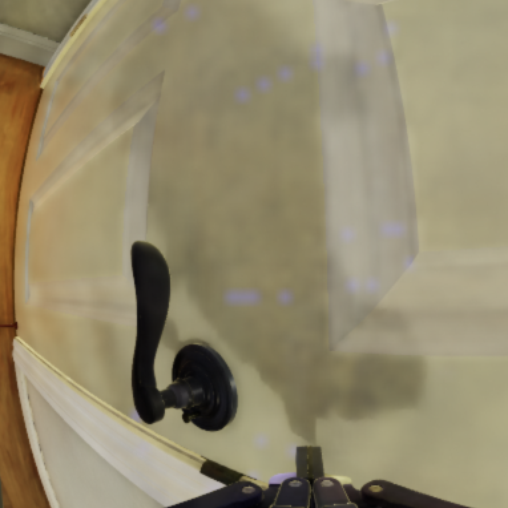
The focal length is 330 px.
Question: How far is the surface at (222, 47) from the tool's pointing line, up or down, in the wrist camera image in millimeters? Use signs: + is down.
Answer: -294

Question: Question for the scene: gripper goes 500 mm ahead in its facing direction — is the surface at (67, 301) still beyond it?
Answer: No.

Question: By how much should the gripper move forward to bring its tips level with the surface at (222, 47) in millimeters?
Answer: 42

